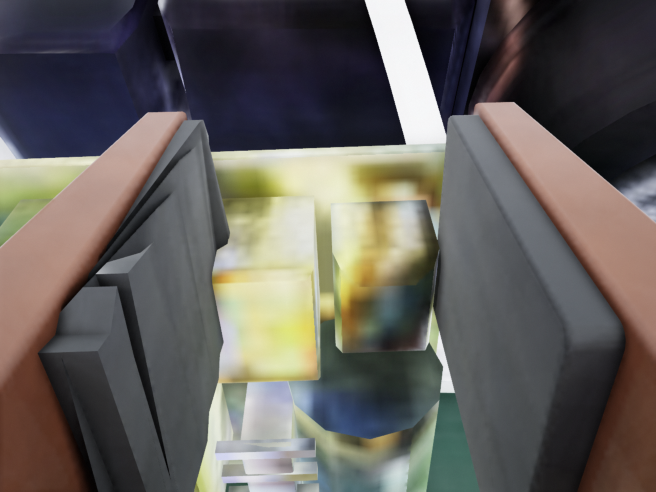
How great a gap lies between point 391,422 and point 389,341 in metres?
0.01

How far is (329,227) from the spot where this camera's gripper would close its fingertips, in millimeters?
10

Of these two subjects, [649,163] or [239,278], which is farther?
[649,163]

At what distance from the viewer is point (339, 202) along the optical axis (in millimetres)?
73

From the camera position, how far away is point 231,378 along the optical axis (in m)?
0.07

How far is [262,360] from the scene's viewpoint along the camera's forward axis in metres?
0.07

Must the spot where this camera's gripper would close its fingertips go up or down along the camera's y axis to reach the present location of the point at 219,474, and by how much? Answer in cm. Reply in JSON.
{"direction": "down", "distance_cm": 4.1}

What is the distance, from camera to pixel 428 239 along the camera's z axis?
0.07 m

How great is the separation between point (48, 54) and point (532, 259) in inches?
4.39

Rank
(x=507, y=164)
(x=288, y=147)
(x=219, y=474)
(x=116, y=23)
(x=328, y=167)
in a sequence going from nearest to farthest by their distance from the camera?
1. (x=507, y=164)
2. (x=328, y=167)
3. (x=219, y=474)
4. (x=116, y=23)
5. (x=288, y=147)

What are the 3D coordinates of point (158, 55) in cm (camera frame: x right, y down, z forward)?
(-4.0, -4.4, 13.0)

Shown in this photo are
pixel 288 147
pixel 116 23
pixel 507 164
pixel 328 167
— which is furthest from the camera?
pixel 288 147

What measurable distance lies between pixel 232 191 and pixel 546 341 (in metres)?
0.05

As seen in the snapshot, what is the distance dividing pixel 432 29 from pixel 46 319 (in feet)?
0.32

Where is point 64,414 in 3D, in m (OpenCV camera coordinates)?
(-0.015, 0.010, 0.032)

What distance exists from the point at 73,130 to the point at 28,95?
12 millimetres

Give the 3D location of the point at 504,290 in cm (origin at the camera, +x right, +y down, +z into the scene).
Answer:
(1.3, 0.3, 4.0)

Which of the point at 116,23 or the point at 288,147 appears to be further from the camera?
the point at 288,147

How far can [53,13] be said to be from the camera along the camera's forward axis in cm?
11.6

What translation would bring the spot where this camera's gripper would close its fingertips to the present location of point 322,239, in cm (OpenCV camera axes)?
(-0.1, 0.2, 1.1)

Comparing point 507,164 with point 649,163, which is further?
point 649,163

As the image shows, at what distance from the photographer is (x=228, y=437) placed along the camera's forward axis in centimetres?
10.0

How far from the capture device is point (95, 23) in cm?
11.3

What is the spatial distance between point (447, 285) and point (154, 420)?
3.4cm

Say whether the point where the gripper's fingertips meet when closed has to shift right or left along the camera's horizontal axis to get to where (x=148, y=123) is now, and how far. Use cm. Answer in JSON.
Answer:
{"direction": "left", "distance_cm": 1.9}

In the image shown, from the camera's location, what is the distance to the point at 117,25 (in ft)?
0.37

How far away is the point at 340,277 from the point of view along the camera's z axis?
6.5cm
